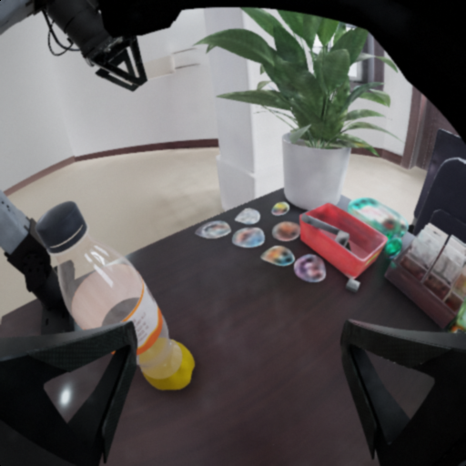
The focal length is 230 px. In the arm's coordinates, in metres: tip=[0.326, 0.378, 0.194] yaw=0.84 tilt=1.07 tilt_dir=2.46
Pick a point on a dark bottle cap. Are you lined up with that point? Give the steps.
Dark bottle cap: at (53, 229)
Where the gripper would land if lowered vertically: (250, 403)
Error right in the image ≈ -0.088 m
Error up in the image ≈ 0.028 m
Image right, in the arm's axes = (cos(yaw), sin(yaw)) = (cos(0.84), sin(0.84)) = (0.667, 0.745)
Image up, in the arm's axes = (-sin(yaw), cos(yaw)) = (-0.745, 0.667)
Move = error right × image right + error up × image up = -0.088 × (0.667, 0.745) + 0.028 × (-0.745, 0.667) = (-0.080, -0.047) m
Target = tip + move = (0.326, 0.378) + (-0.080, -0.047) = (0.246, 0.331) m
Length of the move = √((-0.080)² + (-0.047)²) = 0.093 m
Lined up (within 0.02 m)? 0.093 ≥ 0.02, so no
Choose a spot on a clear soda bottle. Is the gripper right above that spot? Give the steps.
Clear soda bottle: at (112, 278)
Where the gripper would land if lowered vertically: (250, 403)
Error right in the image ≈ -0.073 m
Error up in the image ≈ 0.034 m
Image right, in the arm's axes = (cos(yaw), sin(yaw)) = (cos(0.84), sin(0.84)) = (0.667, 0.745)
Image up, in the arm's axes = (-sin(yaw), cos(yaw)) = (-0.745, 0.667)
Move = error right × image right + error up × image up = -0.073 × (0.667, 0.745) + 0.034 × (-0.745, 0.667) = (-0.074, -0.032) m
Target = tip + move = (0.326, 0.378) + (-0.074, -0.032) = (0.252, 0.346) m
Length of the move = √((-0.074)² + (-0.032)²) = 0.081 m
Lined up (within 0.02 m)? 0.081 ≥ 0.02, so no
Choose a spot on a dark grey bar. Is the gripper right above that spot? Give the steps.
Dark grey bar: at (330, 227)
Where the gripper would land if lowered vertically: (250, 403)
Error right in the image ≈ 0.155 m
Error up in the image ≈ 0.251 m
Image right, in the arm's axes = (cos(yaw), sin(yaw)) = (cos(0.84), sin(0.84)) = (0.667, 0.745)
Image up, in the arm's axes = (-sin(yaw), cos(yaw)) = (-0.745, 0.667)
Move = error right × image right + error up × image up = 0.155 × (0.667, 0.745) + 0.251 × (-0.745, 0.667) = (-0.084, 0.283) m
Target = tip + move = (0.326, 0.378) + (-0.084, 0.283) = (0.242, 0.661) m
Length of the move = √((-0.084)² + 0.283²) = 0.295 m
Lined up (within 0.02 m)? 0.295 ≥ 0.02, so no
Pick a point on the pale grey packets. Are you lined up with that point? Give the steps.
Pale grey packets: at (415, 249)
Where the gripper would land if lowered vertically: (250, 403)
Error right in the image ≈ 0.281 m
Error up in the image ≈ 0.162 m
Image right, in the arm's axes = (cos(yaw), sin(yaw)) = (cos(0.84), sin(0.84)) = (0.667, 0.745)
Image up, in the arm's axes = (-sin(yaw), cos(yaw)) = (-0.745, 0.667)
Move = error right × image right + error up × image up = 0.281 × (0.667, 0.745) + 0.162 × (-0.745, 0.667) = (0.067, 0.317) m
Target = tip + move = (0.326, 0.378) + (0.067, 0.317) = (0.393, 0.695) m
Length of the move = √(0.067² + 0.317²) = 0.324 m
Lined up (within 0.02 m)? 0.324 ≥ 0.02, so no
